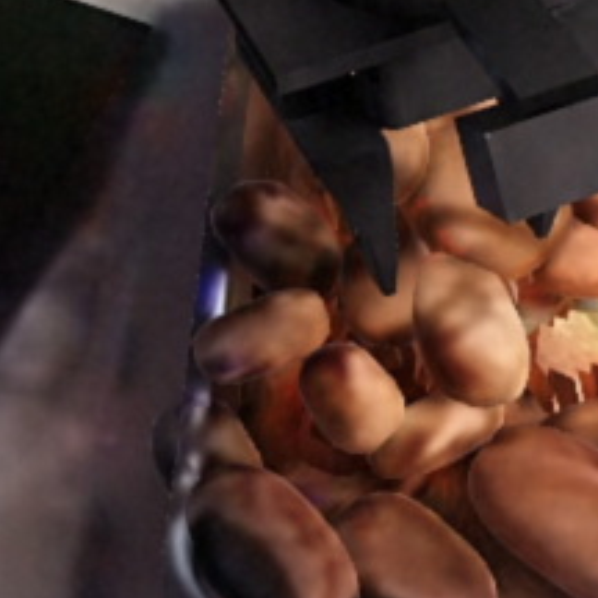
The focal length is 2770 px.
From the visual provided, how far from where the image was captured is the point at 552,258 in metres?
0.812

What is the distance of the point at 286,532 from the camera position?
30.55 inches

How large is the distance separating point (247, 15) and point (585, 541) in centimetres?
17.6

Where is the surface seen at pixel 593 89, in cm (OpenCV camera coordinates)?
(6.8, -4.8, 64.0)

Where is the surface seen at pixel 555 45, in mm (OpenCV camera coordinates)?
(60, -59, 648)

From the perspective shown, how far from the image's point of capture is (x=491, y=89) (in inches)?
27.77

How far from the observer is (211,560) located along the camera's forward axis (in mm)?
776

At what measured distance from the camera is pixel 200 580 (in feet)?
2.559

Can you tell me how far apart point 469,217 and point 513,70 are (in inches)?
6.41

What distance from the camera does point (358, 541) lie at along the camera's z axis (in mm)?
782

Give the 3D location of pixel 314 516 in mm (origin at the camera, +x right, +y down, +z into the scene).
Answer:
(4, 62, 782)

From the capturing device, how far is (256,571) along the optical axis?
770mm

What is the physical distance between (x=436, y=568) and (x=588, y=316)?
98 mm

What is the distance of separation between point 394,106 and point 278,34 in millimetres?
34

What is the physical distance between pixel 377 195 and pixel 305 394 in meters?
0.093

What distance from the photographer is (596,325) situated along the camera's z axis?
82.4cm

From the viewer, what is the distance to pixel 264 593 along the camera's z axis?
76.7 cm
